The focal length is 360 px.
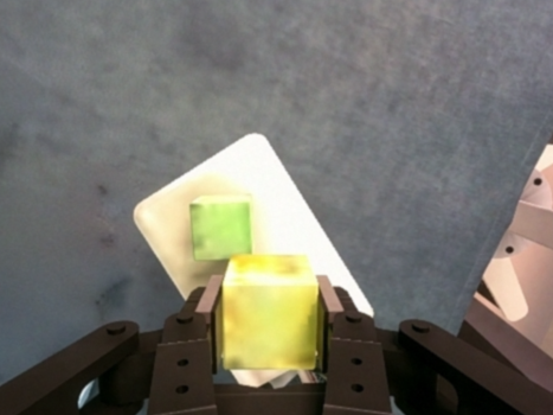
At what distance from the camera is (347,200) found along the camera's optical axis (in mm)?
380

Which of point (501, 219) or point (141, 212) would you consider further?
point (501, 219)

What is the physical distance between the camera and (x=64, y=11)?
32.5 cm

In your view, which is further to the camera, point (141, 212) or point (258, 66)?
point (258, 66)

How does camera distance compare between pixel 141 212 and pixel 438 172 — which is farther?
pixel 438 172

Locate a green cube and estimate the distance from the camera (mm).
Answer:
(214, 235), 213 mm

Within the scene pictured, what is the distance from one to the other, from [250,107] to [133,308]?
0.812 feet

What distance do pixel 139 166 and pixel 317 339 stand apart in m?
0.29

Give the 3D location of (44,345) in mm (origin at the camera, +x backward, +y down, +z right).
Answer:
(-396, 151, -254)

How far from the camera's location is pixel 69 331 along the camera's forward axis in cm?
39.4

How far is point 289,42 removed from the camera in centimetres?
34.2

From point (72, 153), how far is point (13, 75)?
0.274 ft

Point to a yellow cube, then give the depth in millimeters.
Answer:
(284, 319), 131 millimeters

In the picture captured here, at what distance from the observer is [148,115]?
0.35m

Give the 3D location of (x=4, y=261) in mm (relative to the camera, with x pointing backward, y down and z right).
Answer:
(-373, 55, -280)

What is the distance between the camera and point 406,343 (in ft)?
0.33

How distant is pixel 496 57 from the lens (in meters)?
0.36

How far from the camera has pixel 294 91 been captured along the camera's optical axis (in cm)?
35.3

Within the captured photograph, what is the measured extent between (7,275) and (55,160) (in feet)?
0.44
